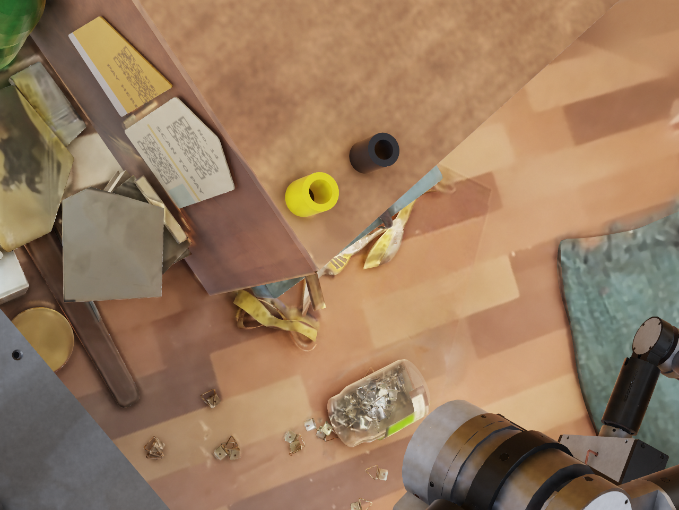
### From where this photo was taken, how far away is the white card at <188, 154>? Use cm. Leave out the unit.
138

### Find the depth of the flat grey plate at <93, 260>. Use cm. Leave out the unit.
145

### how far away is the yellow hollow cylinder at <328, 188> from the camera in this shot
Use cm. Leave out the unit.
126

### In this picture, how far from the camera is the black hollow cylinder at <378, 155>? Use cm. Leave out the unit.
132

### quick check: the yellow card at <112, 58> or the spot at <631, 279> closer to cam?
yellow card at <112, 58>

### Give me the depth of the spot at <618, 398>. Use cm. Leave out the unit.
145

